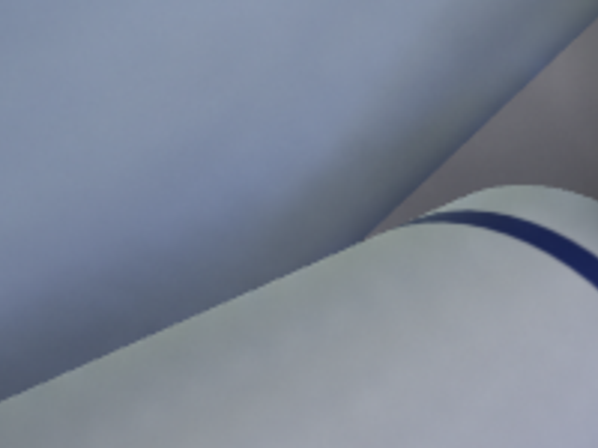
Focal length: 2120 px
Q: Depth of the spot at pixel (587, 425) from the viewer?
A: about 21.3 centimetres
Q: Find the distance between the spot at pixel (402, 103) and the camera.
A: about 27.0 centimetres
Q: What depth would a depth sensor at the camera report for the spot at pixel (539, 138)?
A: about 29.7 centimetres
